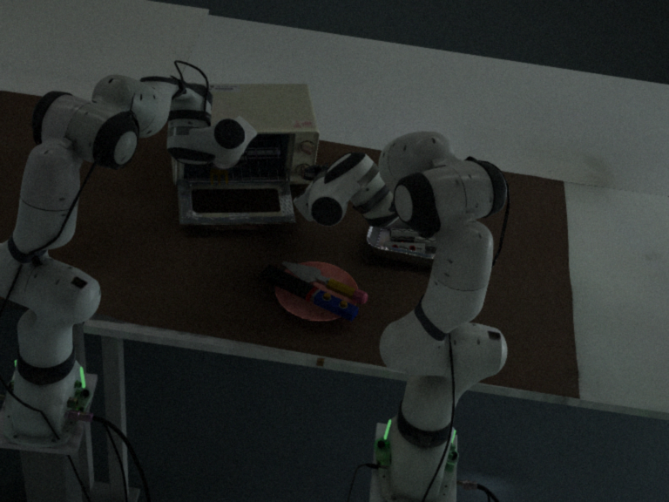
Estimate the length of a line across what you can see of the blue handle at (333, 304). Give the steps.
Physical span ≈ 10.6 cm
Endpoints: (315, 296), (357, 315)
Apparent span = √((357 − 315)² + (315 − 296)²) = 46 px
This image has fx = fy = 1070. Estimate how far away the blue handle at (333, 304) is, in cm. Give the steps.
Distance from the camera = focal length × physical span ÷ apparent span = 1070 × 10.6 ÷ 46 = 246.6 cm
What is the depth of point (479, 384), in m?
2.388
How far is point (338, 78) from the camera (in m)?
3.229
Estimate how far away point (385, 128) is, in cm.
306.7
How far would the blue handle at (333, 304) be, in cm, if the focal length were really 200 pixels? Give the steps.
Distance from the camera = focal length × physical span ÷ apparent span = 200 × 10.6 ÷ 46 = 46.1 cm
